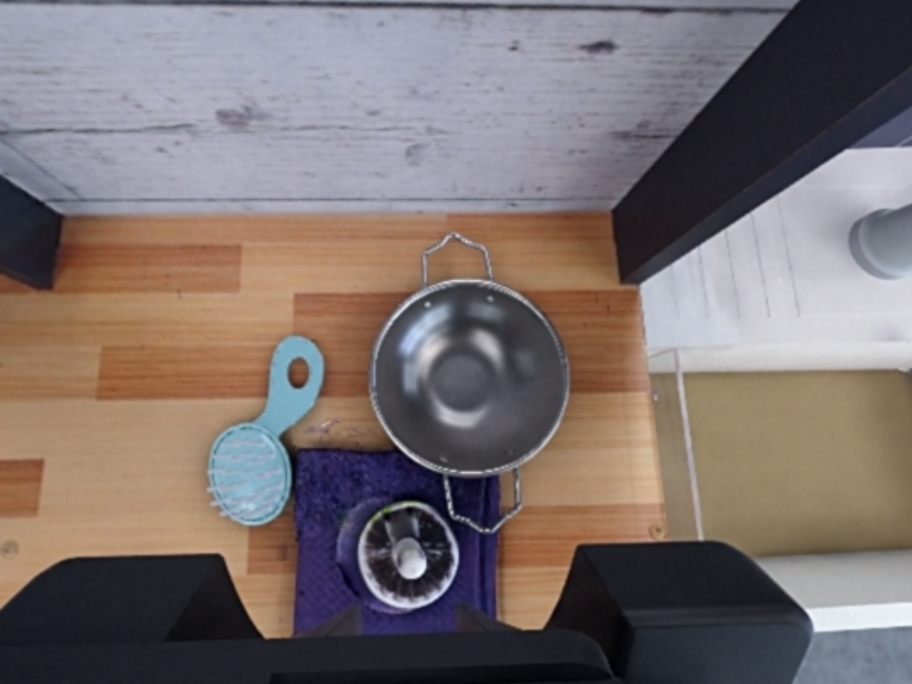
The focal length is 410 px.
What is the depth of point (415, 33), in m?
0.137
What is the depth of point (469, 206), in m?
0.241
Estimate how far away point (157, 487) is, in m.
0.216
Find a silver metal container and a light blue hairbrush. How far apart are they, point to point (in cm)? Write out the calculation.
Silver metal container: pixel (489, 345), depth: about 22.9 cm
Light blue hairbrush: pixel (248, 452), depth: about 20.8 cm
Gap in the image plane: about 13.9 cm
Depth gap = 22.9 - 20.8 = 2.1 cm
Straight-line distance = sqrt(gap in the image plane^2 + depth gap^2) = sqrt(13.9^2 + 2.1^2) = 14.1 cm
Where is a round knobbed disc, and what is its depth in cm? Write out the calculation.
Pixel: (415, 562)
Edges: (408, 501), (408, 607)
Span in the image = 607 - 501 = 106 px
Actual span: about 4.7 cm
Distance from the camera = focal length * actual span / span in the image = 410 * 4.7 / 106 = 18.2 cm
